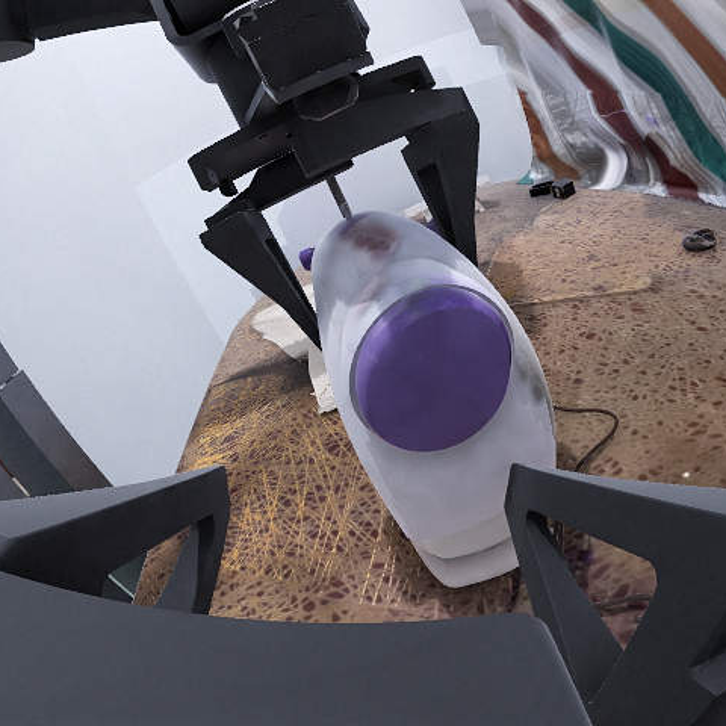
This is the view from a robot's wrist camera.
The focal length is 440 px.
(1) The white mini sewing machine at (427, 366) right of the gripper? Yes or no?
Solution: yes
(2) Along the approach direction, how far must the gripper still advance to reach the white mini sewing machine (millimetres)?
Solution: 26 millimeters
(3) How much farther forward along the gripper's pointing direction is the point at (333, 241) than the fingertips (millimetres)?
Solution: 100 millimeters
